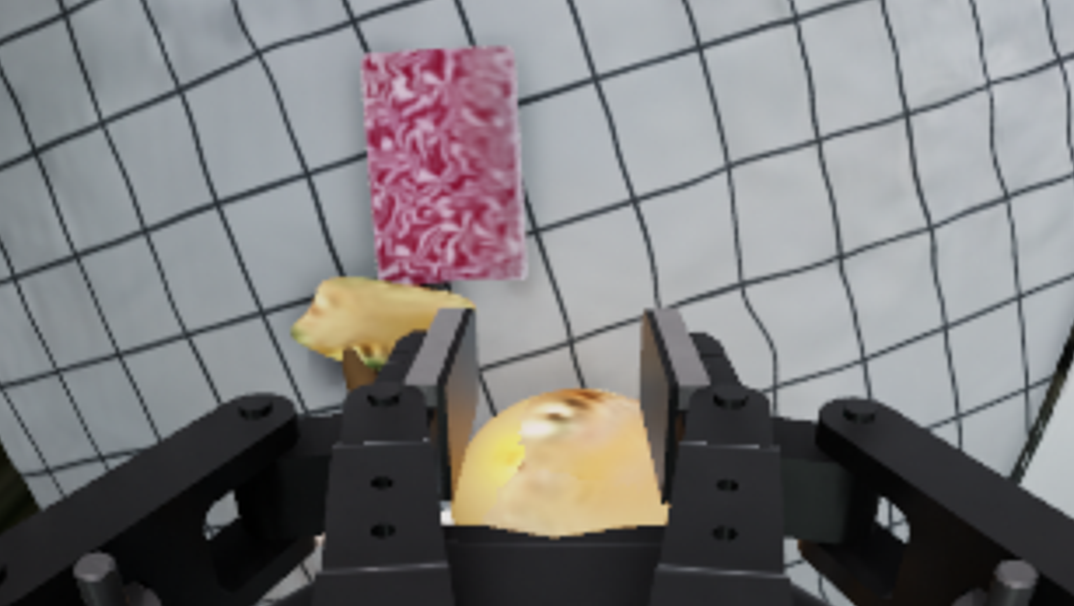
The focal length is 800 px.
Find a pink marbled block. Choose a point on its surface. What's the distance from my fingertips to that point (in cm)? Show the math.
Where the fingertips would meet: at (558, 366), depth ~ 15.1 cm
Pink marbled block: at (439, 187), depth ~ 28.9 cm
Ahead = object depth - fingertip depth = 28.9 - 15.1 = 13.8 cm
Right of the fingertips ~ -4.6 cm
Down from the fingertips ~ -3.4 cm
Total distance = sqrt(ahead**2 + right**2 + down**2) = sqrt(13.8**2 + (-4.6)**2 + (-3.4)**2) = 14.9 cm
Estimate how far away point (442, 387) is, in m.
0.119
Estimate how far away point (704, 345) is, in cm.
14.4
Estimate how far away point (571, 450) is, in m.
0.250
